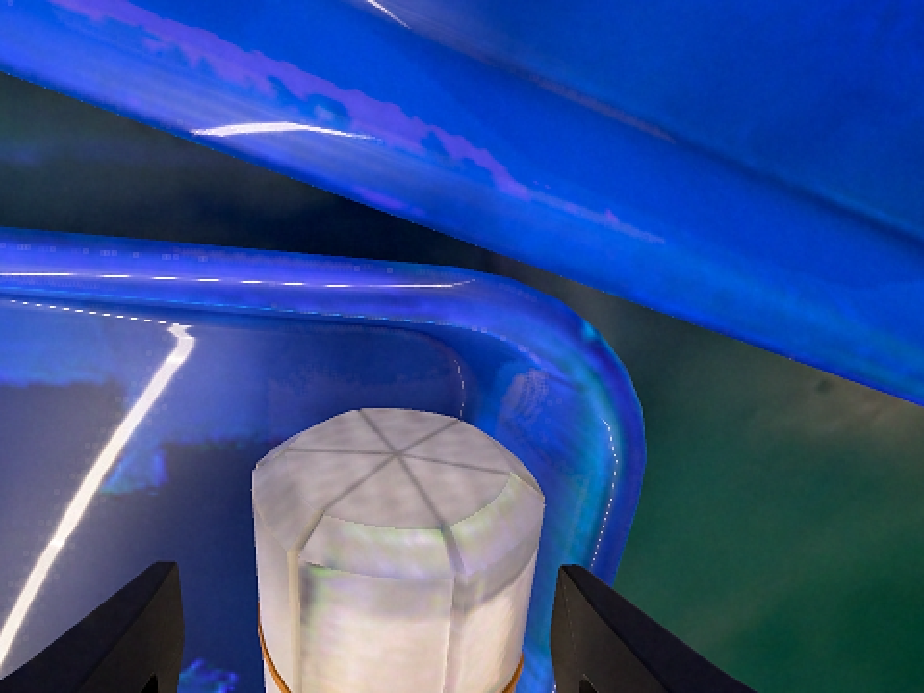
How much space is there between your fingertips and pixel (108, 588)? I need it in metres.
0.06 m
How much space is there between your fingertips and pixel (784, 230)? I need it in metres.
0.08 m
How much space is there between your fingertips and pixel (645, 58)? I need it in metres.
0.08 m
